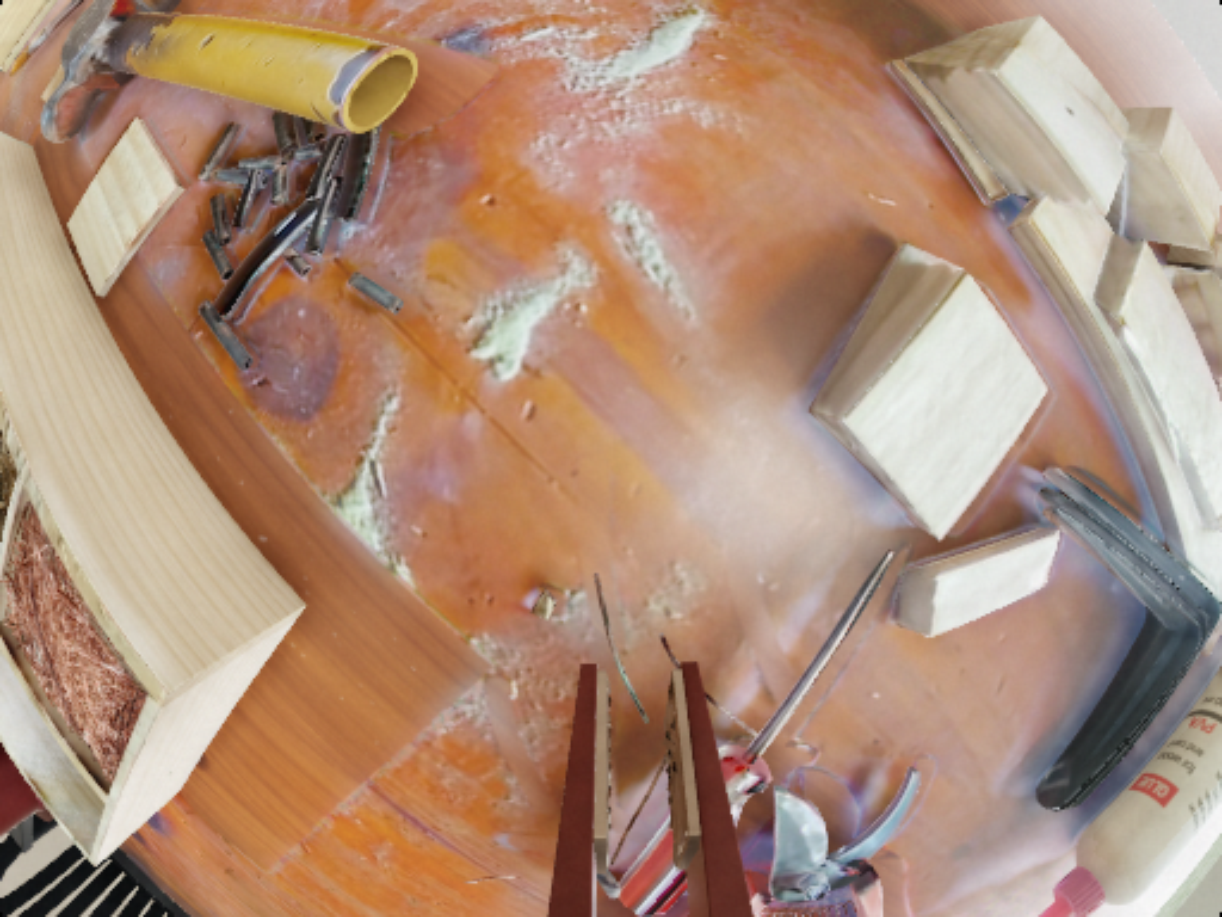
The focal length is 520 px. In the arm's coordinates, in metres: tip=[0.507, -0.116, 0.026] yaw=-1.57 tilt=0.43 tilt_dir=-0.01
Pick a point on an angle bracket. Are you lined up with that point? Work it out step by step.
Angle bracket: pixel (1111, 536)
Spot straight below the gripper: (633, 652)
Gap right in the image ≈ 0.162 m
Gap up in the image ≈ 0.027 m
Image right, in the arm's axes = (cos(yaw), sin(yaw)) = (cos(-1.57), sin(-1.57)) = (0.001, -1.000)
Image up, in the arm's axes = (-sin(yaw), cos(yaw)) = (1.000, 0.001)
Move = gap right × image right + gap up × image up = 0.162 × (0.001, -1.000) + 0.027 × (1.000, 0.001) = (0.027, -0.162) m
Target = tip + move = (0.507, -0.116) + (0.027, -0.162) = (0.534, -0.278) m
Distance to move = √(0.027² + (-0.162)²) = 0.164 m
Lined up (within 0.02 m)? 0.164 ≥ 0.02, so no
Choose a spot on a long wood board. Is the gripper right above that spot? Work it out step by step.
Long wood board: pixel (1063, 247)
Spot straight below the gripper: (633, 652)
Gap right in the image ≈ 0.140 m
Gap up in the image ≈ 0.121 m
Image right, in the arm's axes = (cos(yaw), sin(yaw)) = (cos(-1.57), sin(-1.57)) = (0.001, -1.000)
Image up, in the arm's axes = (-sin(yaw), cos(yaw)) = (1.000, 0.001)
Move = gap right × image right + gap up × image up = 0.140 × (0.001, -1.000) + 0.121 × (1.000, 0.001) = (0.121, -0.140) m
Target = tip + move = (0.507, -0.116) + (0.121, -0.140) = (0.628, -0.256) m
Distance to move = √(0.121² + (-0.140)²) = 0.185 m
Lined up (within 0.02 m)? 0.185 ≥ 0.02, so no
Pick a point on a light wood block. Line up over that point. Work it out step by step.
Light wood block: pixel (955, 364)
Spot straight below the gripper: (633, 652)
Gap right in the image ≈ 0.085 m
Gap up in the image ≈ 0.078 m
Image right, in the arm's axes = (cos(yaw), sin(yaw)) = (cos(-1.57), sin(-1.57)) = (0.001, -1.000)
Image up, in the arm's axes = (-sin(yaw), cos(yaw)) = (1.000, 0.001)
Move = gap right × image right + gap up × image up = 0.085 × (0.001, -1.000) + 0.078 × (1.000, 0.001) = (0.078, -0.085) m
Target = tip + move = (0.507, -0.116) + (0.078, -0.085) = (0.585, -0.201) m
Distance to move = √(0.078² + (-0.085)²) = 0.115 m
Lined up to begin with (within 0.02 m)? 0.115 ≥ 0.02, so no
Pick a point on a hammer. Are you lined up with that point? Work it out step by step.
Hammer: pixel (218, 51)
Spot straight below the gripper: (633, 652)
Gap right in the image ≈ -0.129 m
Gap up in the image ≈ 0.183 m
Image right, in the arm's axes = (cos(yaw), sin(yaw)) = (cos(-1.57), sin(-1.57)) = (0.001, -1.000)
Image up, in the arm's axes = (-sin(yaw), cos(yaw)) = (1.000, 0.001)
Move = gap right × image right + gap up × image up = -0.129 × (0.001, -1.000) + 0.183 × (1.000, 0.001) = (0.183, 0.129) m
Target = tip + move = (0.507, -0.116) + (0.183, 0.129) = (0.690, 0.013) m
Distance to move = √(0.183² + 0.129²) = 0.224 m
Lined up (within 0.02 m)? 0.224 ≥ 0.02, so no
